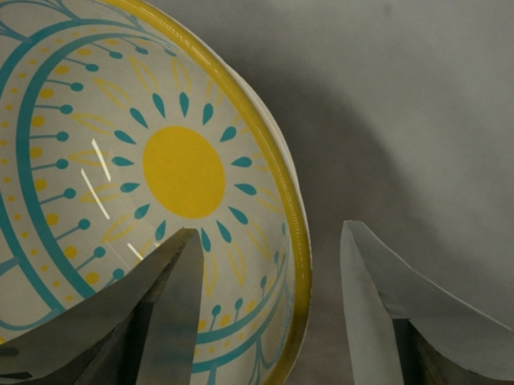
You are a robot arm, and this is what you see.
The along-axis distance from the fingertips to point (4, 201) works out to 1.2 inches.
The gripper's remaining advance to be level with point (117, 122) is 2.0 inches.
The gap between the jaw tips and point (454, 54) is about 2.5 inches.
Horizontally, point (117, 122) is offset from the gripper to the left.
